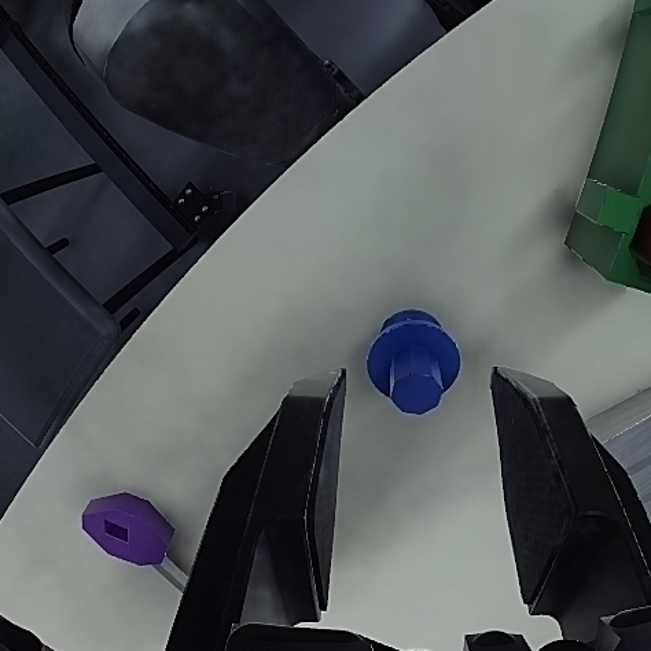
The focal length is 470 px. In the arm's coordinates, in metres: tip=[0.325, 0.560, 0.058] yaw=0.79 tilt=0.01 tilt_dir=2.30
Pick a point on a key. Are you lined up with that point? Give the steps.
Key: pixel (111, 525)
Where the gripper would land: (412, 359)
Error right in the picture ≈ -0.120 m
Error up in the picture ≈ -0.096 m
Picture right, in the arm's axes = (cos(yaw), sin(yaw)) = (cos(0.79), sin(0.79)) = (0.704, 0.710)
Picture up, in the arm's axes = (-sin(yaw), cos(yaw)) = (-0.710, 0.704)
Move = error right × picture right + error up × picture up = -0.120 × (0.704, 0.710) + (-0.096) × (-0.710, 0.704) = (-0.016, -0.153) m
New position = tip + move = (0.325, 0.560) + (-0.016, -0.153) = (0.309, 0.407) m
Distance to move = √((-0.016)² + (-0.153)²) = 0.154 m
Lined up (within 0.02 m)? 0.154 ≥ 0.02, so no
